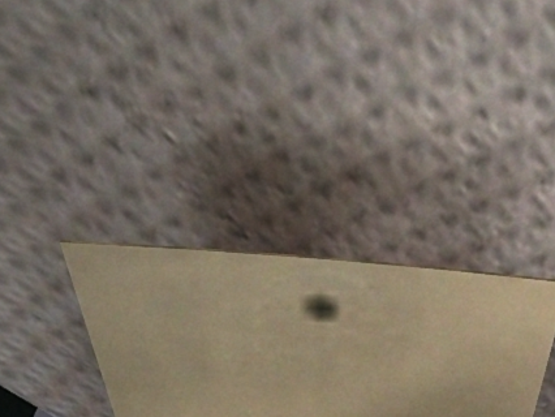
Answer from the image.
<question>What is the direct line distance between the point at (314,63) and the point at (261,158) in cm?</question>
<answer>2.5 centimetres.</answer>
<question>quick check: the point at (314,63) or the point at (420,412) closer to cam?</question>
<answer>The point at (420,412).</answer>
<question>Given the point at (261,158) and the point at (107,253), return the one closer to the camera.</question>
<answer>The point at (107,253).</answer>
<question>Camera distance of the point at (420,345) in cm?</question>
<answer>9.9 centimetres.</answer>
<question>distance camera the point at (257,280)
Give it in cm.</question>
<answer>9.5 centimetres.</answer>
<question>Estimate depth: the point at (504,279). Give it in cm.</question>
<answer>9.0 centimetres.</answer>
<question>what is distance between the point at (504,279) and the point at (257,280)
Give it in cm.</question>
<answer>3.4 centimetres.</answer>
